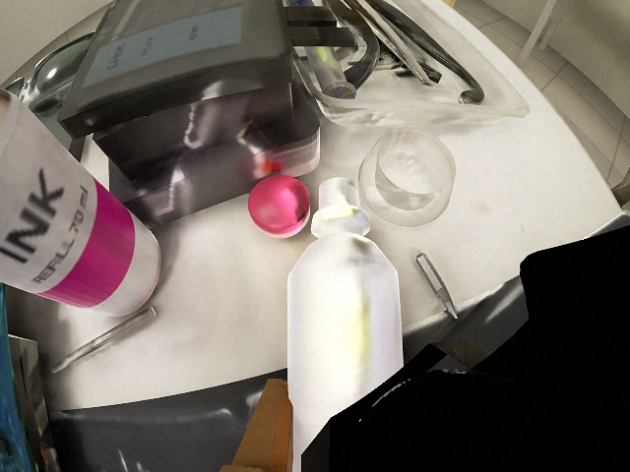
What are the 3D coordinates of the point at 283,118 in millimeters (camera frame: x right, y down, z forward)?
(-11, -41, 103)

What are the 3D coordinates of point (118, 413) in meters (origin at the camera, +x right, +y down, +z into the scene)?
(-0.072, 0.065, 0.086)

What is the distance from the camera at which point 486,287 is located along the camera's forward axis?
0.346 ft

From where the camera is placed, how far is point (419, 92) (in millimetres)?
141

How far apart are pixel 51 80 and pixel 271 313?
7.61 inches

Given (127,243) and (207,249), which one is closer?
(127,243)

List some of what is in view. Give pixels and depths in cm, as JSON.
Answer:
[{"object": "tweezers", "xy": [406, 56], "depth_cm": 12.7}, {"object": "grey laptop battery", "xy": [230, 51], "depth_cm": 7.2}, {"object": "clear small cup", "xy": [409, 161], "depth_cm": 12.2}, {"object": "pink bottle cap", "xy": [275, 214], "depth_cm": 10.6}]

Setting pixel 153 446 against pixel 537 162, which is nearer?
pixel 153 446

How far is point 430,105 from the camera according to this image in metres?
0.109

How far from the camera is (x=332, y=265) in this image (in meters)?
0.070

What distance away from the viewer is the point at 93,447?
0.079m

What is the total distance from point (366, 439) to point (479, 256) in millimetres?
113

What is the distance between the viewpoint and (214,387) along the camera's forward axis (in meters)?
0.092

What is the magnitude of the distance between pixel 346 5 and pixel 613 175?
1913 mm

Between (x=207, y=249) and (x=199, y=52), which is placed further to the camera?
(x=207, y=249)

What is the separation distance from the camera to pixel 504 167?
0.126 metres

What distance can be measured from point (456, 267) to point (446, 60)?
119 millimetres

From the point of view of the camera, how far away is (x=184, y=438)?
8.4 centimetres
